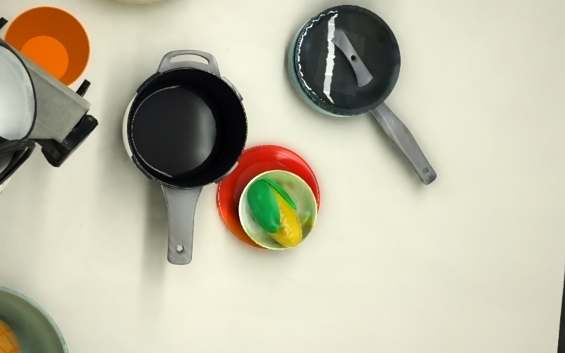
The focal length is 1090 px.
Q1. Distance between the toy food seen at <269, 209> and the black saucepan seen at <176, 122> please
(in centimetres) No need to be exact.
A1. 13 centimetres

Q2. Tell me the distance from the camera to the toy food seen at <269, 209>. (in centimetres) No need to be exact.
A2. 107 centimetres

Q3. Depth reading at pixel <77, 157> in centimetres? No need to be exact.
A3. 108 centimetres

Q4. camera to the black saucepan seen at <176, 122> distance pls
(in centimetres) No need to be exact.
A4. 110 centimetres

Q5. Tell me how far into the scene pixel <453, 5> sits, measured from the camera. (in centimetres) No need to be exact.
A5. 118 centimetres

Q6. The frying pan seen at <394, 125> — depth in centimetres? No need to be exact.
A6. 113 centimetres

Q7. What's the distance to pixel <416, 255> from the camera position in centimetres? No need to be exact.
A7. 116 centimetres

